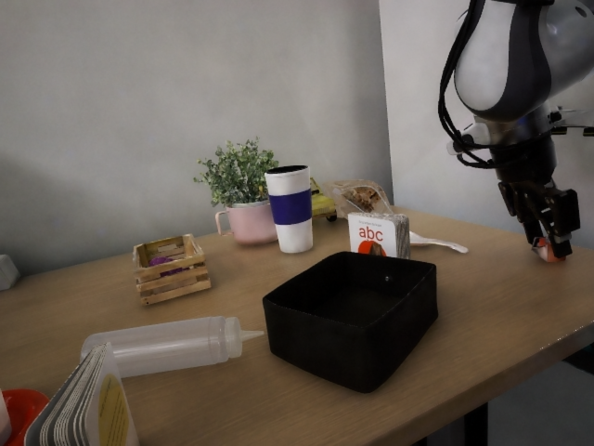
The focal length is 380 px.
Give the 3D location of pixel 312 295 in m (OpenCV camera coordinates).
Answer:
(0.020, 0.092, 0.482)

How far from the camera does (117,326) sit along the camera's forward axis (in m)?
0.53

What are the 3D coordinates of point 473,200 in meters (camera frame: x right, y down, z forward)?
(0.406, -0.052, 0.863)

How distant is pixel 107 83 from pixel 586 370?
1.08 m

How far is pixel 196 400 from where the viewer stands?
0.36 m

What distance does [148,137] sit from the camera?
890mm

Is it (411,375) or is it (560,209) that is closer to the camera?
(411,375)

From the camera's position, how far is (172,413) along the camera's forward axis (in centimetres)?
35.1

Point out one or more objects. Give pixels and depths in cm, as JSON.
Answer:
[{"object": "pink mug", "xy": [245, 226], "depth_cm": 79.8}, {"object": "wooden crate", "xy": [186, 286], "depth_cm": 60.6}, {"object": "clear squeeze bottle", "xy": [138, 350], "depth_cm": 39.0}, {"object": "white cup", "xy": [294, 184], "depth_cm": 69.4}, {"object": "green potted plant", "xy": [230, 170], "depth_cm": 79.8}, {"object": "black box", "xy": [339, 341], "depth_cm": 34.5}]

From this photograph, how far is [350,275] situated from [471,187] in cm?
49.0

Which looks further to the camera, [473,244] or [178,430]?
[473,244]

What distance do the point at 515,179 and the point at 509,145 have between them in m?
0.05

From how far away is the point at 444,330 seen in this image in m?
0.43

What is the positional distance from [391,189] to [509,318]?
82.0cm

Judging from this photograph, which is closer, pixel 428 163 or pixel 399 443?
pixel 399 443

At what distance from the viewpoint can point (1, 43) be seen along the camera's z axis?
0.75m

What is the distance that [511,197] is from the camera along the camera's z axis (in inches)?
23.61

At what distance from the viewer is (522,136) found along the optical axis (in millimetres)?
477
